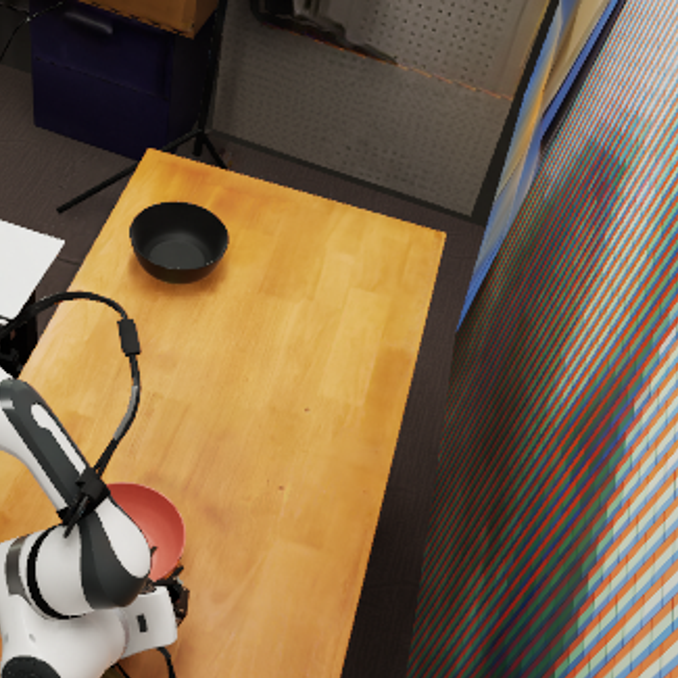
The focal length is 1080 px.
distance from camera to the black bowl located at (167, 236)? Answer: 1.90 metres.
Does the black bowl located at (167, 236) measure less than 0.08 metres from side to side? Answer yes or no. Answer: No.
